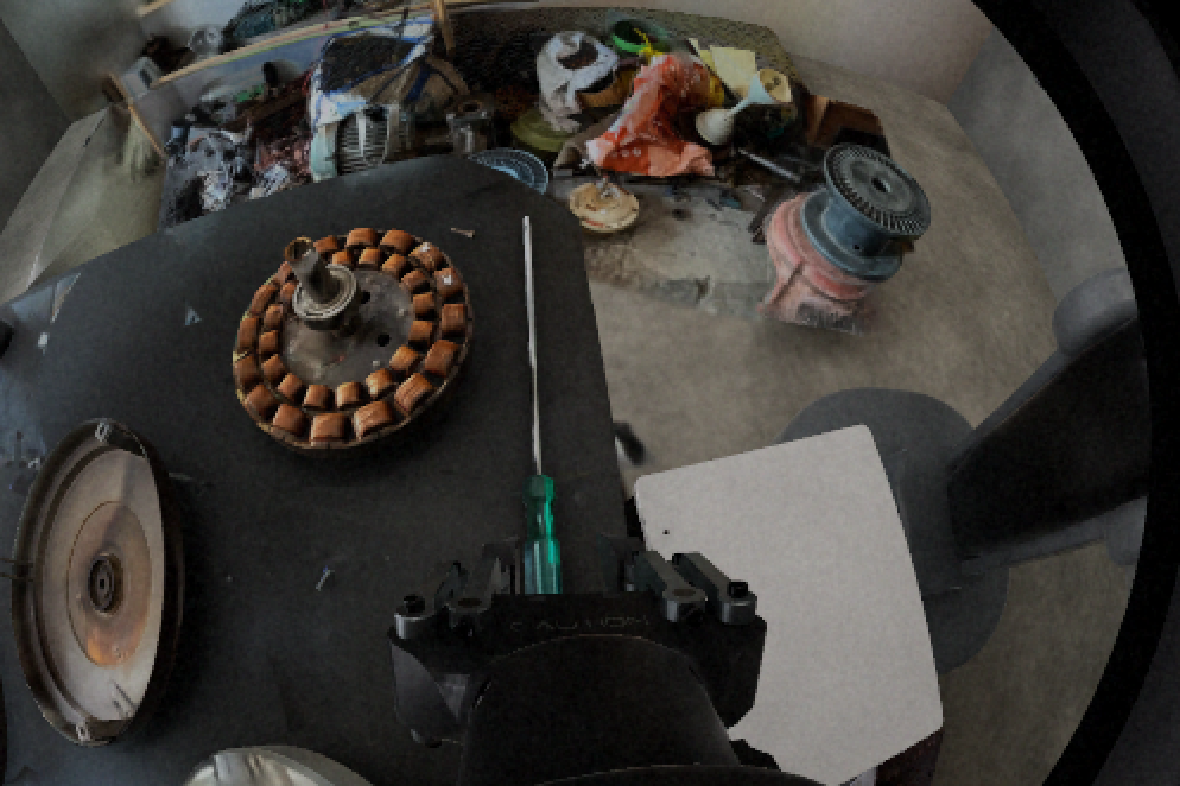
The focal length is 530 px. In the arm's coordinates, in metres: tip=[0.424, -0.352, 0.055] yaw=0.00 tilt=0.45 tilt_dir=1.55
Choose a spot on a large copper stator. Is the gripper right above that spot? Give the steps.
Large copper stator: at (397, 343)
Spot straight below the gripper: (555, 549)
Gap right in the picture: about -0.082 m
Gap up in the picture: about 0.108 m
Picture right, in the arm's axes = (cos(yaw), sin(yaw)) = (cos(0.00), sin(0.00)) = (1.000, 0.000)
Picture up, in the arm's axes = (-sin(yaw), cos(yaw)) = (0.000, 1.000)
Move = gap right * picture right + gap up * picture up = -0.082 * (1.000, 0.000) + 0.108 * (0.000, 1.000) = (-0.082, 0.108) m
Target = tip + move = (0.424, -0.352) + (-0.082, 0.108) = (0.342, -0.244) m
Length of the move = sqrt((-0.082)^2 + 0.108^2) = 0.136 m
Lined up (within 0.02 m)? 0.136 >= 0.02, so no
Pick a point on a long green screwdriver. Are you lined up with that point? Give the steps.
Long green screwdriver: at (540, 490)
Spot straight below the gripper: (555, 549)
Gap right in the picture: about -0.008 m
Gap up in the picture: about 0.031 m
Picture right, in the arm's axes = (cos(yaw), sin(yaw)) = (cos(0.00), sin(0.00)) = (1.000, 0.000)
Picture up, in the arm's axes = (-sin(yaw), cos(yaw)) = (0.000, 1.000)
Move = gap right * picture right + gap up * picture up = -0.008 * (1.000, 0.000) + 0.031 * (0.000, 1.000) = (-0.008, 0.031) m
Target = tip + move = (0.424, -0.352) + (-0.008, 0.031) = (0.416, -0.321) m
Length of the move = sqrt((-0.008)^2 + 0.031^2) = 0.032 m
Lined up (within 0.02 m)? 0.032 >= 0.02, so no
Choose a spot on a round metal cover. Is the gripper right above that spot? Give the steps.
Round metal cover: at (77, 597)
Spot straight below the gripper: (555, 549)
Gap right in the picture: about -0.331 m
Gap up in the picture: about -0.041 m
Picture right, in the arm's axes = (cos(yaw), sin(yaw)) = (cos(0.00), sin(0.00)) = (1.000, 0.000)
Picture up, in the arm's axes = (-sin(yaw), cos(yaw)) = (0.000, 1.000)
Move = gap right * picture right + gap up * picture up = -0.331 * (1.000, 0.000) + (-0.041) * (0.000, 1.000) = (-0.331, -0.041) m
Target = tip + move = (0.424, -0.352) + (-0.331, -0.041) = (0.093, -0.393) m
Length of the move = sqrt((-0.331)^2 + (-0.041)^2) = 0.334 m
Lined up (within 0.02 m)? 0.334 >= 0.02, so no
